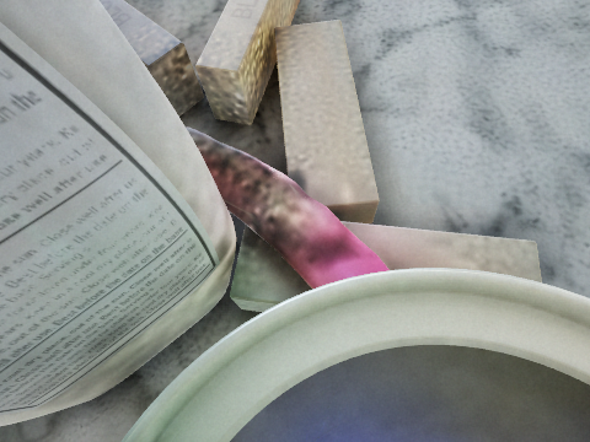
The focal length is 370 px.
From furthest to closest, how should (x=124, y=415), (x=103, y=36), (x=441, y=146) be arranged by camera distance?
1. (x=441, y=146)
2. (x=124, y=415)
3. (x=103, y=36)

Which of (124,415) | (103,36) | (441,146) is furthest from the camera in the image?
(441,146)

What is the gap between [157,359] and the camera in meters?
0.103

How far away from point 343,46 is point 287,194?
0.213ft

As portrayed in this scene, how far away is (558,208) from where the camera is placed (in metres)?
0.114

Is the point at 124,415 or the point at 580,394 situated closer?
the point at 580,394

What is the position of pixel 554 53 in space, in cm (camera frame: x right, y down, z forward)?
(9.8, -6.3, 14.1)

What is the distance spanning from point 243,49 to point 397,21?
0.075 meters

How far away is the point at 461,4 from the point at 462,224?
10.2cm

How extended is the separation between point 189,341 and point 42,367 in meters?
0.043

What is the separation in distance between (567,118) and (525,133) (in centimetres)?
1.6

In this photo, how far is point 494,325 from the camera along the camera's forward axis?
46 mm

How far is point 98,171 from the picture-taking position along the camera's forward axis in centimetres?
4.3

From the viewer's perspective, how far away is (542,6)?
0.152 meters

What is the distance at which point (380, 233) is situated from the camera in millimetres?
98

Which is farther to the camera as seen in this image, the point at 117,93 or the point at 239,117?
the point at 239,117

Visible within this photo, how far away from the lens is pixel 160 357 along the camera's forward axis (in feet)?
0.337

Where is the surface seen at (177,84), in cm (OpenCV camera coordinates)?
(-4.0, -4.7, 12.8)

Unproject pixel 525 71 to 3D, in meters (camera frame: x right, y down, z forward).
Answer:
(0.085, -0.055, 0.138)

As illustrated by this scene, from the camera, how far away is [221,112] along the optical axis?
0.432ft

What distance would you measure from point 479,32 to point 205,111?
11.2cm

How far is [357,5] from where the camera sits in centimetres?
16.0

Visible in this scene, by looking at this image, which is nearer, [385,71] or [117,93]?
[117,93]
